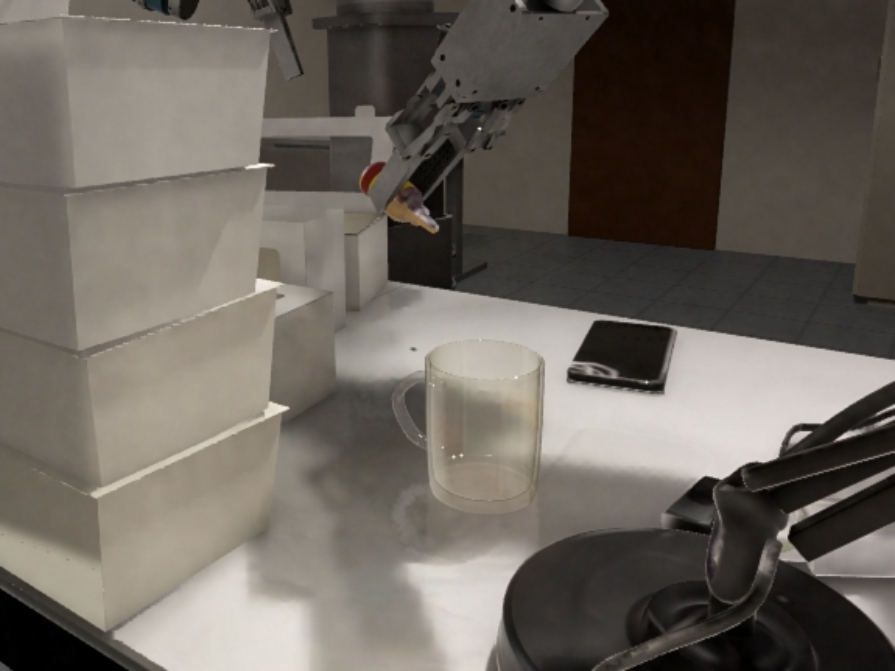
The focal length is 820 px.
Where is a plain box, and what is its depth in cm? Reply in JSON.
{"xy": [81, 123], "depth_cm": 34.5}
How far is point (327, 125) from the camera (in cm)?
101.9
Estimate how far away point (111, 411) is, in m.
0.383
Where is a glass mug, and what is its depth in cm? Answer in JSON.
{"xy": [477, 477], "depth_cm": 47.6}
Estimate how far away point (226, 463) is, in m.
0.444
